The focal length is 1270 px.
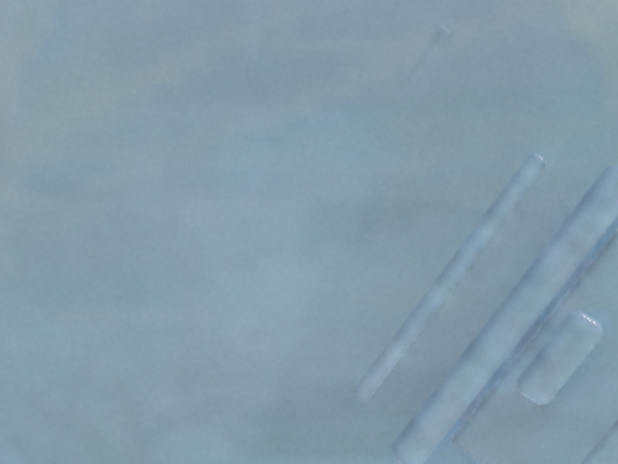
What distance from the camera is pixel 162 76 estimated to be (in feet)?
0.299

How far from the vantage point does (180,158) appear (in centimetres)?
9.3

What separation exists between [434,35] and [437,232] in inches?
0.58

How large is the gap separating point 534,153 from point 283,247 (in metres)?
0.020

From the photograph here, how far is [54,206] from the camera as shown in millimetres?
96

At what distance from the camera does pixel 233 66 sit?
91mm

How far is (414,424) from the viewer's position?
0.099 meters

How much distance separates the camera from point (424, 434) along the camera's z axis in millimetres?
98

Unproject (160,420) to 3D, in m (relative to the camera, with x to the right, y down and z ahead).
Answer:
(-0.012, 0.015, 0.101)

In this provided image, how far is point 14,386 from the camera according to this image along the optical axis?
0.332ft

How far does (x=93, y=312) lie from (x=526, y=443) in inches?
1.38

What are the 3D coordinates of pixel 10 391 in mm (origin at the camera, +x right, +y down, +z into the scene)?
(-23, 12, 101)

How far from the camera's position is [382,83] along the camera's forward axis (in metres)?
0.090

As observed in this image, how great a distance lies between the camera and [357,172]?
92 millimetres

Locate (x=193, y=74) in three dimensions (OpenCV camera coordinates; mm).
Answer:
(-8, -11, 91)
